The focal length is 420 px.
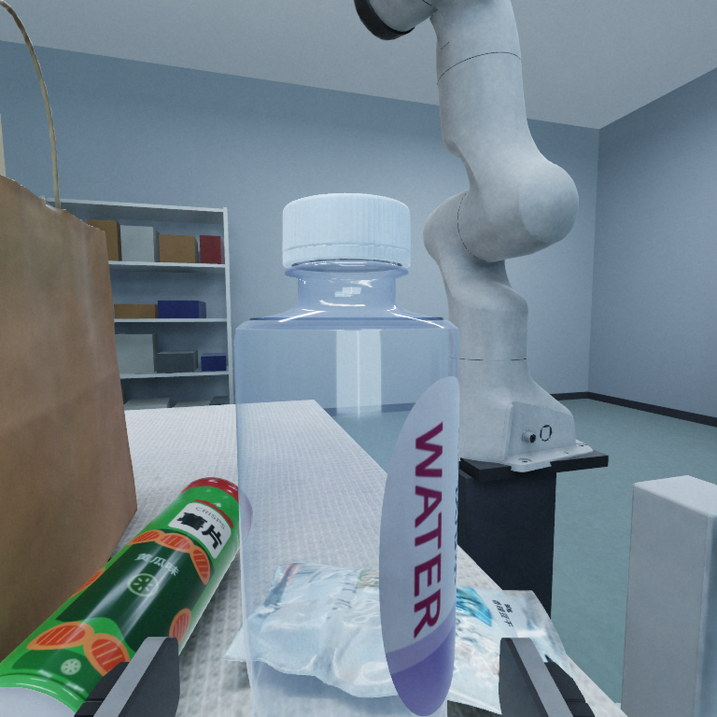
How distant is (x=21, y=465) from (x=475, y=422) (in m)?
0.490

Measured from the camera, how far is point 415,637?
91 mm

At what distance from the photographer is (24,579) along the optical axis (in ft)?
0.753

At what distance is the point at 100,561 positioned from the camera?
0.340 meters

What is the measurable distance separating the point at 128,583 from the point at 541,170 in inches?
21.29

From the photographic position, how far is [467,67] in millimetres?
533

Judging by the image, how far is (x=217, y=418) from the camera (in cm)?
88.4

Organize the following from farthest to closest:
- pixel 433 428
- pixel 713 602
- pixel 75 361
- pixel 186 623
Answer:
1. pixel 713 602
2. pixel 75 361
3. pixel 186 623
4. pixel 433 428

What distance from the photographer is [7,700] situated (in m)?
0.164

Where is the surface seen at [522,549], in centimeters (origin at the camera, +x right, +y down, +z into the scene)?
(22.6, 26.3, 58.4)

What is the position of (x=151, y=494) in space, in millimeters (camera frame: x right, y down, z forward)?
(-244, 160, 501)

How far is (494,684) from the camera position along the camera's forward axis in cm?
21.9

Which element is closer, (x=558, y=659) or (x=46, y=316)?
(x=558, y=659)

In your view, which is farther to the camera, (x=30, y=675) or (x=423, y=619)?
(x=30, y=675)

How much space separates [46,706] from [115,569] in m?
0.073

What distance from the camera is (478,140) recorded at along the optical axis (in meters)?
0.536

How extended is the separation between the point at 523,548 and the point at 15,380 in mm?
599
